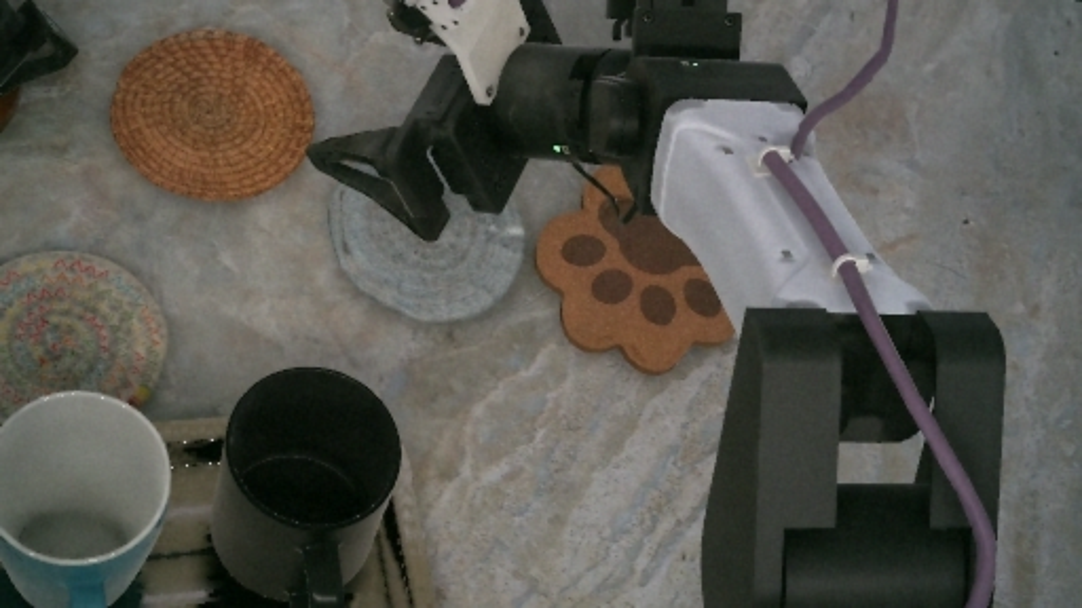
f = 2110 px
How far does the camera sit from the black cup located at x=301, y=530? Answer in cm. Approximately 94.0 centimetres
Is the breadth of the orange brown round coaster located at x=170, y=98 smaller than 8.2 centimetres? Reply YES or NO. NO
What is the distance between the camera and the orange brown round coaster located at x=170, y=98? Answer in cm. Approximately 114.0 centimetres
